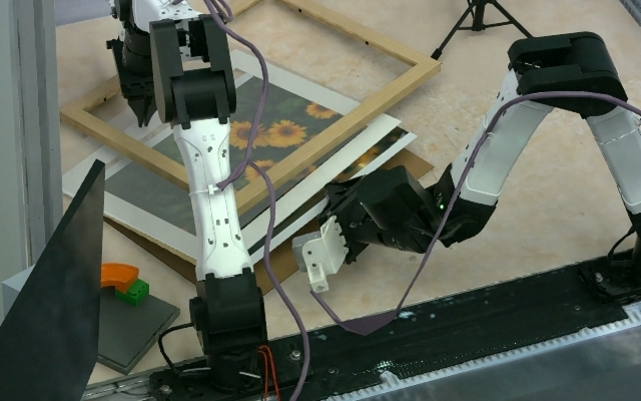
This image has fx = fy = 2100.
**Please tell me whether the green block at column 134, row 296 or the black tripod stand at column 477, row 25 is farther from the camera. Answer in a sentence.**
Of the green block at column 134, row 296 and the black tripod stand at column 477, row 25, the camera is farther from the black tripod stand.

**Please tell me whether the spot at pixel column 200, row 130 or the spot at pixel column 371, row 72 is farther from the camera. Answer in a sentence.**
Of the spot at pixel column 200, row 130 and the spot at pixel column 371, row 72, the camera is farther from the spot at pixel column 371, row 72.

**How much distance lies between the green block at column 134, row 296 and the black tripod stand at column 477, row 25, point to point? Answer in a sentence.**
A string stretched from the green block at column 134, row 296 to the black tripod stand at column 477, row 25 would measure 0.78 m.

**If I'm looking through this camera, how far away is the orange arch block at column 120, row 273? Answer in a sentence.**
From the lens, the orange arch block at column 120, row 273 is about 2.72 m away.

**camera to the spot at pixel column 313, row 140 distance pls
Answer in a sentence.**
Judging by eye, the spot at pixel column 313, row 140 is 2.93 m from the camera.

